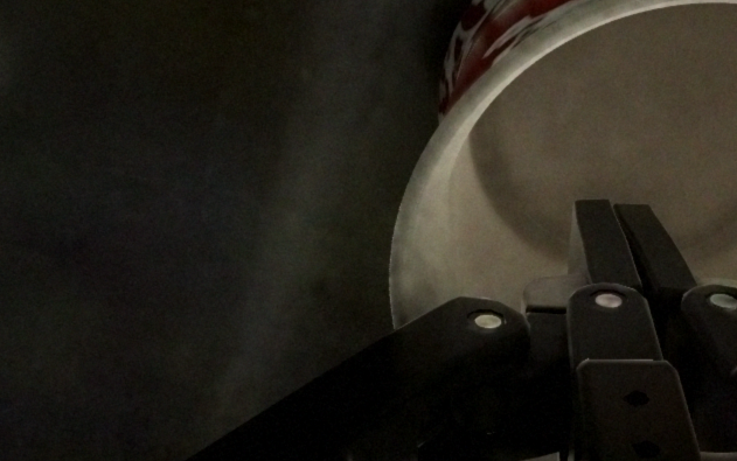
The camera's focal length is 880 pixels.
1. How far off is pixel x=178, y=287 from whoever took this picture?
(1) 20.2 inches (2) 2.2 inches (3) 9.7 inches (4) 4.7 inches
3
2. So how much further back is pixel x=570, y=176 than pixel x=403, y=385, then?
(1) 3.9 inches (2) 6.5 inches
1
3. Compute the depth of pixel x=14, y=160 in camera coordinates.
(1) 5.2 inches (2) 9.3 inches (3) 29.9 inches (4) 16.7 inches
2
